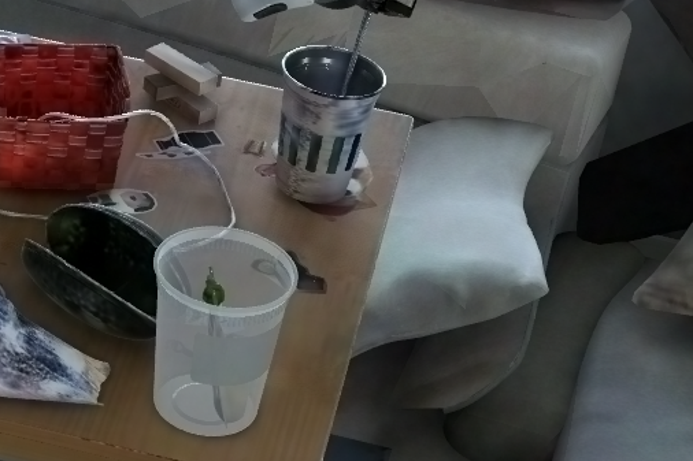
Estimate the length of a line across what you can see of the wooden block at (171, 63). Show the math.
Actual size ≈ 7.7 cm
Edges: (147, 49), (213, 88)
Size in pixels = √((213 - 147)² + (88 - 49)²) = 77 px
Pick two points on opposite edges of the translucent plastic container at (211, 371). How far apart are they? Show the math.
Actual size ≈ 16.8 cm
Edges: (225, 227), (225, 435)
Size in pixels = 435 - 227 = 208 px
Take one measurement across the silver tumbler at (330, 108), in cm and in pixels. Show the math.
Actual size ≈ 14.5 cm
Edges: (326, 203), (334, 46)
Size in pixels = √((334 - 326)² + (203 - 46)²) = 157 px
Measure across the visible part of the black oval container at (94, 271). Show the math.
Actual size ≈ 10.2 cm
Edges: (79, 319), (116, 209)
Size in pixels = √((116 - 79)² + (319 - 209)²) = 116 px
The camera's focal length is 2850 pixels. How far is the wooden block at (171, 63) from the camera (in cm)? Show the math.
Depth = focal length · actual size / size in pixels = 2850 · 7.7 / 77 = 285.0 cm
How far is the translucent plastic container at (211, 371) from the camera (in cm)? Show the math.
Depth = focal length · actual size / size in pixels = 2850 · 16.8 / 208 = 230.2 cm
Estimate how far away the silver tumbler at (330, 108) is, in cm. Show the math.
Depth = focal length · actual size / size in pixels = 2850 · 14.5 / 157 = 263.2 cm
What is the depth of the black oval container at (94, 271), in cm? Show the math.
Depth = focal length · actual size / size in pixels = 2850 · 10.2 / 116 = 250.6 cm
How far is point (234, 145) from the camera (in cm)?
270.4
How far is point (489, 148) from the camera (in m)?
3.500
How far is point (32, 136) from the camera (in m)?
2.557
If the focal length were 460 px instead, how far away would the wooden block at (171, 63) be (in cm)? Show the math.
Depth = focal length · actual size / size in pixels = 460 · 7.7 / 77 = 46.0 cm
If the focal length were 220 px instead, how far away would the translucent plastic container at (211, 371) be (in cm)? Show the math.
Depth = focal length · actual size / size in pixels = 220 · 16.8 / 208 = 17.8 cm
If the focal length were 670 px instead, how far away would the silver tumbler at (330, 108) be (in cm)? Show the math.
Depth = focal length · actual size / size in pixels = 670 · 14.5 / 157 = 61.9 cm
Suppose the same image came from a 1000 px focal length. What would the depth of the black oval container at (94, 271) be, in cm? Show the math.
Depth = focal length · actual size / size in pixels = 1000 · 10.2 / 116 = 87.9 cm
